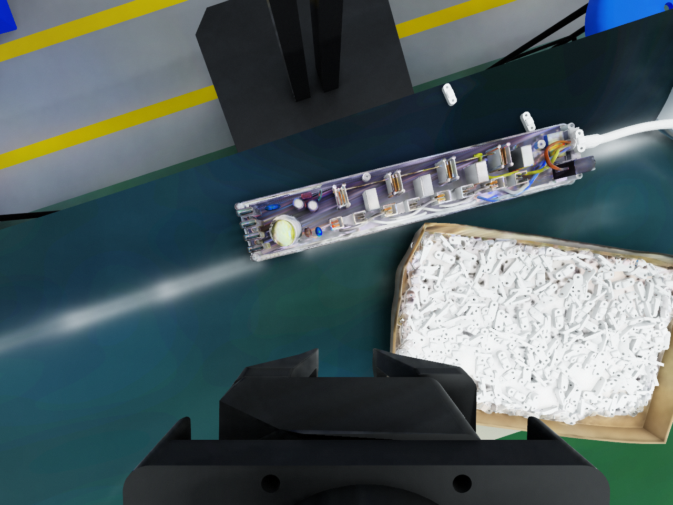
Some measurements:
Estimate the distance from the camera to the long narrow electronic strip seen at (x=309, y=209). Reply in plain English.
The distance from the camera to the long narrow electronic strip seen at (x=309, y=209) is 19.2 cm.
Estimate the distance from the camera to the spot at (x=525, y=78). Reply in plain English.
The distance from the camera to the spot at (x=525, y=78) is 21.8 cm.
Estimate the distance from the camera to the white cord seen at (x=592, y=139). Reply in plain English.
The distance from the camera to the white cord seen at (x=592, y=139) is 20.0 cm.
